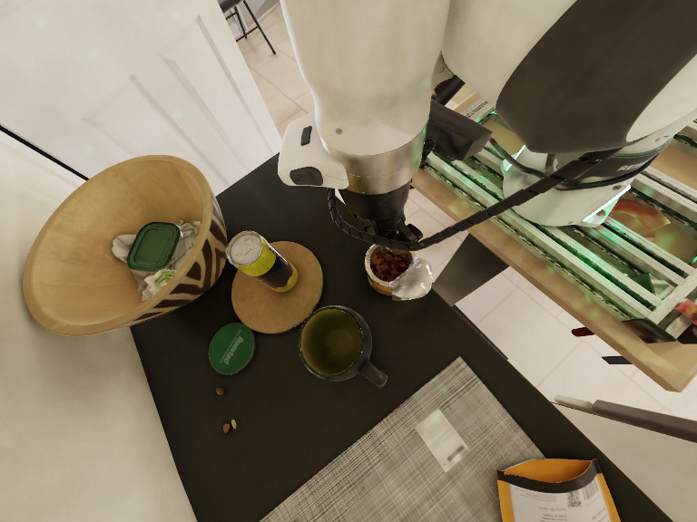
depth from camera for the green disc seen at [228, 339]
(A) 0.673m
(B) 0.433m
(C) 0.279m
=> B
Say which is more distant from the camera: the surface at [437, 240] or the opened can seen at [413, 285].
(A) the surface at [437, 240]
(B) the opened can seen at [413, 285]
=> B
Is the surface at [72, 227] less than 0.2m from the camera?
(A) No
(B) Yes
=> A
So how far away from us is the green square lid seen at [155, 249] in this picture?
(A) 0.249m
(B) 0.431m
(C) 1.283m
(D) 0.743m
=> B
I need to know: is the drink can seen at [270, 262] nearer the camera than the wooden bowl seen at [69, 265] is?
(A) Yes
(B) No
=> A
Is it the black mug seen at [341, 333] or the surface at [608, 6] that's closer to the camera?
(A) the black mug seen at [341, 333]
(B) the surface at [608, 6]
=> B
Give the 3D distance separating the opened can seen at [413, 285] and the wooden bowl seen at [69, 265].
(A) 0.144m
(B) 0.289m
(C) 1.169m
(D) 0.581m
=> D
